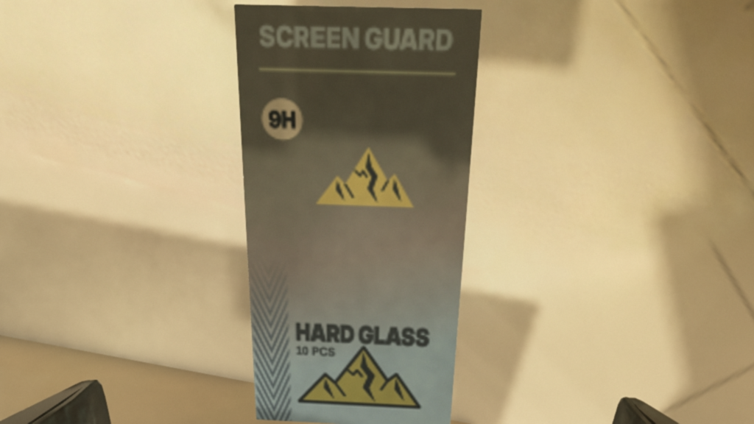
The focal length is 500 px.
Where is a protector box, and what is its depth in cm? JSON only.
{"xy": [344, 326], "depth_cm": 22.3}
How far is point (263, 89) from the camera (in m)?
0.195
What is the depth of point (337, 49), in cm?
19.0
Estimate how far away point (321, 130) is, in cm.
19.9
